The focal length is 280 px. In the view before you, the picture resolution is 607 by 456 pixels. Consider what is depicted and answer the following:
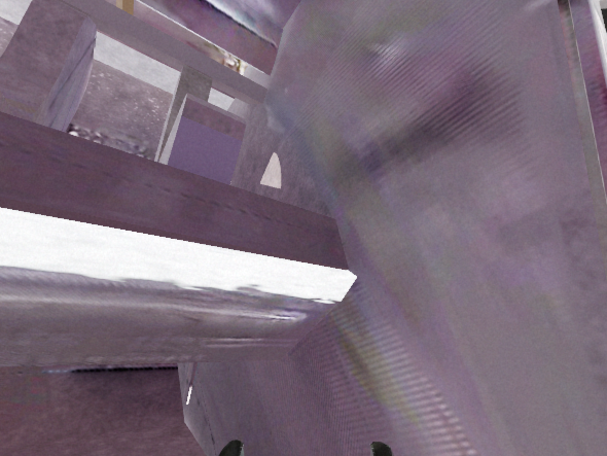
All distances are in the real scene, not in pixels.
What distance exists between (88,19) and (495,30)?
15.72 inches

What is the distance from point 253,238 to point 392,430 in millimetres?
107

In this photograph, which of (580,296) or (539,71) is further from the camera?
(539,71)

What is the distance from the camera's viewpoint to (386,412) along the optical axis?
132 millimetres

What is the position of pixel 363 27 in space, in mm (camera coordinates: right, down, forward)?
(53, -175, 241)

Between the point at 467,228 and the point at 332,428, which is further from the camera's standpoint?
the point at 332,428

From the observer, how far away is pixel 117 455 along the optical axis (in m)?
0.265

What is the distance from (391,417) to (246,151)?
37.5 cm

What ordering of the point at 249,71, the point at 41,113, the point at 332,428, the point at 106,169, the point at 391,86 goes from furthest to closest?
the point at 249,71
the point at 41,113
the point at 391,86
the point at 332,428
the point at 106,169

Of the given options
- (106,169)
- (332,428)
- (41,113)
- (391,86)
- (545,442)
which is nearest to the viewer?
(545,442)

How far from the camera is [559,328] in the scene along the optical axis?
0.088 m

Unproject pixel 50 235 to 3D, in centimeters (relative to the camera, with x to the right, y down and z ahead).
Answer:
(-7.8, 0.2, 9.0)

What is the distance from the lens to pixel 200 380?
366 mm

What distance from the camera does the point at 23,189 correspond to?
0.090 metres

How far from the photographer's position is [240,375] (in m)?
0.273

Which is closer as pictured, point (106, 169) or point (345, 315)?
point (106, 169)

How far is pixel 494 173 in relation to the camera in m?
0.116

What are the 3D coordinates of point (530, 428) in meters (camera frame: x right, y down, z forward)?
(0.072, 0.063, 0.088)

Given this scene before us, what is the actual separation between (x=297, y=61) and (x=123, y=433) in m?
0.457

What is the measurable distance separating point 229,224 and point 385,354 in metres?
0.099

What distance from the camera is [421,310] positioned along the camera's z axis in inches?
5.11

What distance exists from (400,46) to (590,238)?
0.548ft

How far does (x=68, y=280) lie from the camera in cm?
10.1
